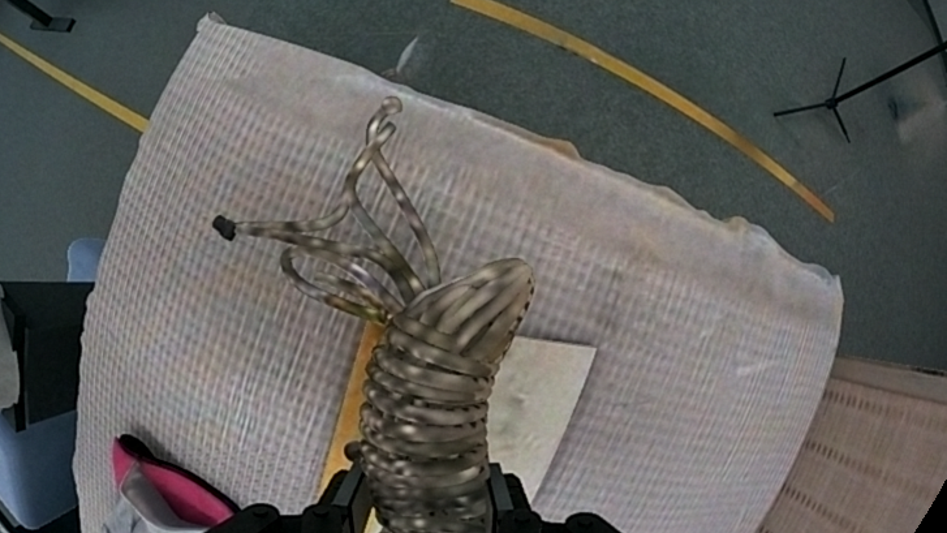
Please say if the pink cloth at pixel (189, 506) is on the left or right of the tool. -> left
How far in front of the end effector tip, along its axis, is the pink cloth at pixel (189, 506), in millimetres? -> 105
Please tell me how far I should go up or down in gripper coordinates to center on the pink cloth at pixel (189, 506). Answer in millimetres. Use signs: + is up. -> -130
